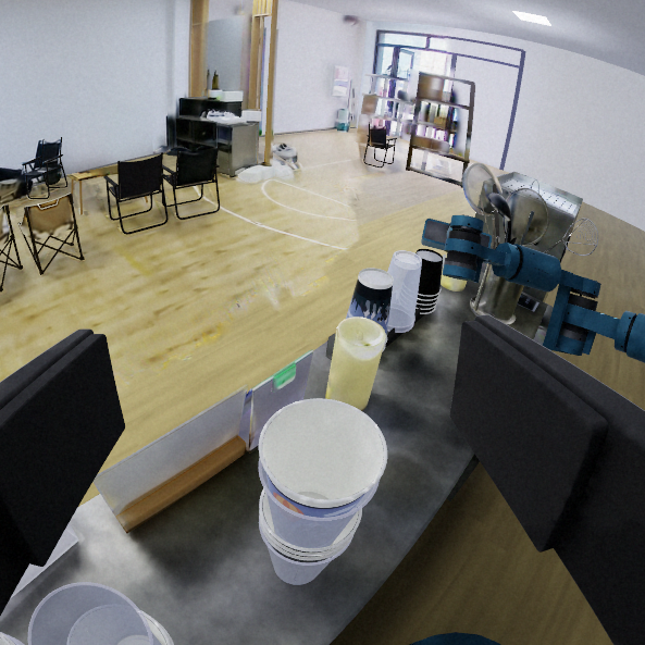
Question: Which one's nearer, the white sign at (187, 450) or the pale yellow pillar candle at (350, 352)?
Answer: the white sign

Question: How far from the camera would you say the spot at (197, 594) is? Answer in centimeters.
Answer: about 37.0 cm

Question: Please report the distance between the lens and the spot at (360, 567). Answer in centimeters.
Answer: about 42.7 cm

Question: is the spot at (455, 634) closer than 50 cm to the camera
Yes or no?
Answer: no

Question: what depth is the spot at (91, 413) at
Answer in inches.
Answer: about 2.4 in

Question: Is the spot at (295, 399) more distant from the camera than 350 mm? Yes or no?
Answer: yes

